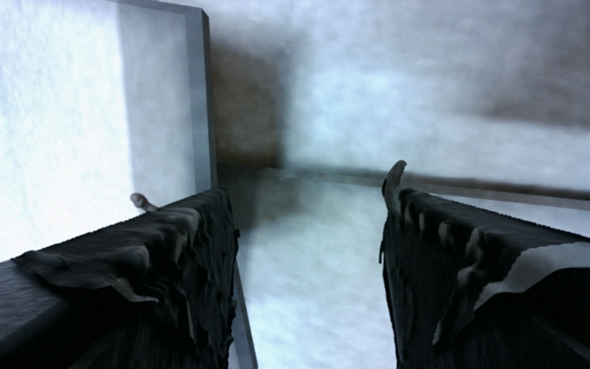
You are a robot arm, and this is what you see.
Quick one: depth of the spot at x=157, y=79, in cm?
~8 cm.
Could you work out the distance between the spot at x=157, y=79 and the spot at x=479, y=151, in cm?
~6 cm.
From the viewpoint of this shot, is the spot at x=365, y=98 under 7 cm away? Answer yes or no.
No.
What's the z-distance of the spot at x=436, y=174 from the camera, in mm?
~101 mm.
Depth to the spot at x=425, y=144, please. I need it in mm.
~100 mm.
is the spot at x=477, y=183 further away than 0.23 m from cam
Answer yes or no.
No.
